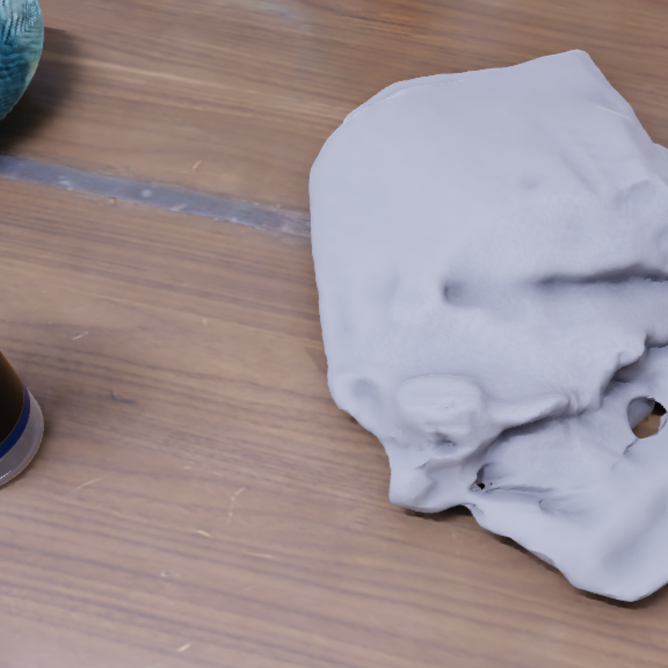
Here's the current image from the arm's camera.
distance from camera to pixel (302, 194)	0.534m
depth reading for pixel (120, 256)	0.516m
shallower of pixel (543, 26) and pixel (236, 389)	pixel (236, 389)
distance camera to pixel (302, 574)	0.403m
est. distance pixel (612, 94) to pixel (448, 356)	0.213m
